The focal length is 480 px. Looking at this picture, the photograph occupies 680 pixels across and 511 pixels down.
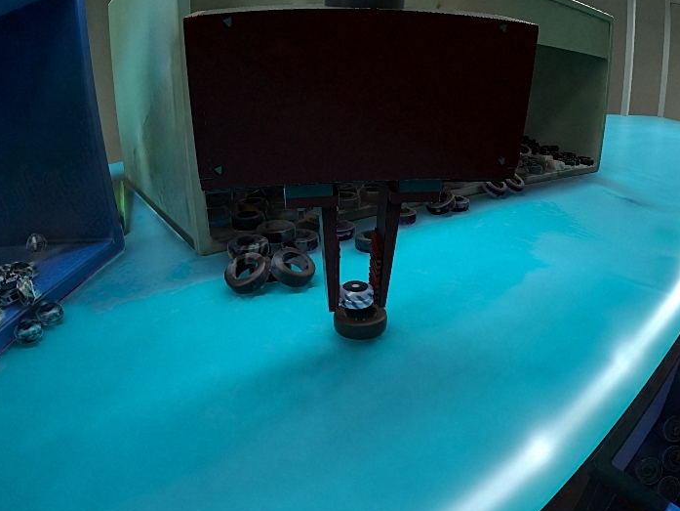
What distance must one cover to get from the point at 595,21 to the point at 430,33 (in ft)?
2.268

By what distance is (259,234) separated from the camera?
42.8cm

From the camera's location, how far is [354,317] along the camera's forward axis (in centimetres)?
32.5

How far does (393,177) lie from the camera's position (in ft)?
0.756

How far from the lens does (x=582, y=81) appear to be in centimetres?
77.9

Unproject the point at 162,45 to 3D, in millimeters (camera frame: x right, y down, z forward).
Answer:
(-161, -194, 388)

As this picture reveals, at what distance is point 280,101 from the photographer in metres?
0.202

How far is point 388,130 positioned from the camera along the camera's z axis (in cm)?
21.7

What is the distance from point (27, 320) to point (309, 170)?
24.7cm

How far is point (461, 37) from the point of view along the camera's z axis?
0.644 feet

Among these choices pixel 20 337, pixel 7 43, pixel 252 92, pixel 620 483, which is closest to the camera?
pixel 252 92

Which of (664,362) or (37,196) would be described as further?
(664,362)

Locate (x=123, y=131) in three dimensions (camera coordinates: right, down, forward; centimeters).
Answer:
(-32.2, -18.9, 64.7)

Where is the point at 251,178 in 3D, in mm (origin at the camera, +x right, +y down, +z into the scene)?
(-42, -37, 220)

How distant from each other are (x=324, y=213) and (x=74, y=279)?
0.840 feet

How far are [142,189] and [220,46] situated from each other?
1.526 ft

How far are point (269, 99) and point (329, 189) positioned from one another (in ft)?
0.178

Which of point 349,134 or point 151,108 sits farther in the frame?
point 151,108

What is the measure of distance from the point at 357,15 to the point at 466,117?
72mm

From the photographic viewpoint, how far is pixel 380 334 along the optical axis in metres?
0.305

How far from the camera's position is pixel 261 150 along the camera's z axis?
214mm

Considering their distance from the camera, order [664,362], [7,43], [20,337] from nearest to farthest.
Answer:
[20,337], [7,43], [664,362]

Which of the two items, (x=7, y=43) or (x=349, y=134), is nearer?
(x=349, y=134)
